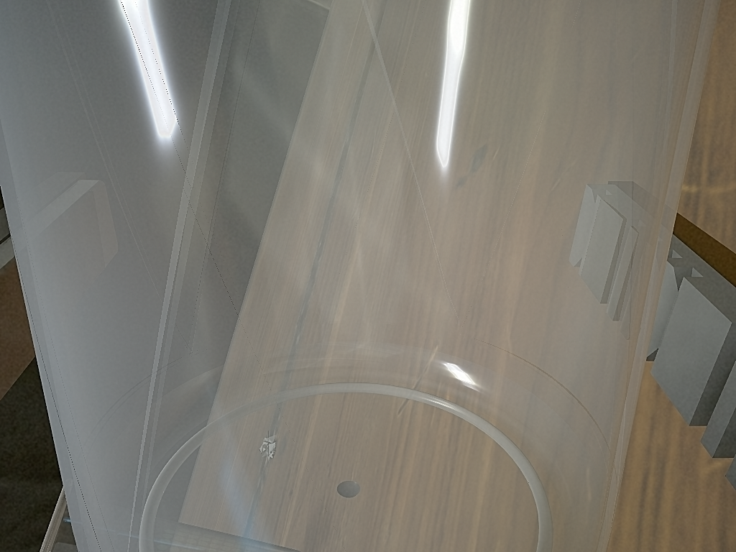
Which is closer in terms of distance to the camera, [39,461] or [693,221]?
[693,221]

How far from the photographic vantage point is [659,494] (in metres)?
0.131

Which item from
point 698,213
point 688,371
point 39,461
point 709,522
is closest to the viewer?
point 688,371

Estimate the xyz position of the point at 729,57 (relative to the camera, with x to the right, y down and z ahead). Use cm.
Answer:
(9.9, -6.0, 15.3)

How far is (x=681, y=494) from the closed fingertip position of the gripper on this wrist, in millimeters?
104

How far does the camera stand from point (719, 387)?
0.052 meters

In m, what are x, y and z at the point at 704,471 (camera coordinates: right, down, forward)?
(0.074, 0.043, 0.124)

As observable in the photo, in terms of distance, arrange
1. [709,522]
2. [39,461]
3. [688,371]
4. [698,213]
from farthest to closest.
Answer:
1. [39,461]
2. [698,213]
3. [709,522]
4. [688,371]

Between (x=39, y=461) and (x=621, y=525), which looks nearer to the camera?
(x=621, y=525)

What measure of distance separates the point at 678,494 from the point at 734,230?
0.064m

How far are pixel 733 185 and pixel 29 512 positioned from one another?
0.666 m

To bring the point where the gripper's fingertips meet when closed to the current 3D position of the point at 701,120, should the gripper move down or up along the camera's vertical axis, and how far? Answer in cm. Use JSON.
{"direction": "up", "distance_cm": 3.5}

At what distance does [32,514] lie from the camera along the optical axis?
0.571 m

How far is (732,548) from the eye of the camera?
0.114m

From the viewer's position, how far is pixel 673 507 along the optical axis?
12.8 cm

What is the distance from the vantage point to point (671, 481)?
0.130 m

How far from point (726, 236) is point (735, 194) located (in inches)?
0.43

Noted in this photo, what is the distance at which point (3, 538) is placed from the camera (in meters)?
0.556

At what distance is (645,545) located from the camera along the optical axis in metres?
0.130

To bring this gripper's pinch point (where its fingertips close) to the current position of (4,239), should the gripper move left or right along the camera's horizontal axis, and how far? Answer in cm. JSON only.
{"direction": "left", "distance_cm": 3.6}

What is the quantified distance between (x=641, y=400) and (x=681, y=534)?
3.2 cm

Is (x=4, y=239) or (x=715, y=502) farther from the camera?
(x=715, y=502)

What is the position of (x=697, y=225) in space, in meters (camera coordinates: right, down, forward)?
(0.085, -0.013, 0.145)

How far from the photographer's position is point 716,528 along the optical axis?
0.118 m

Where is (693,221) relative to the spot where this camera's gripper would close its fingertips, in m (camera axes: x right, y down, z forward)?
(0.088, -0.006, 0.067)

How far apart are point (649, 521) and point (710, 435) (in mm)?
98

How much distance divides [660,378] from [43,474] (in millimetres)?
669
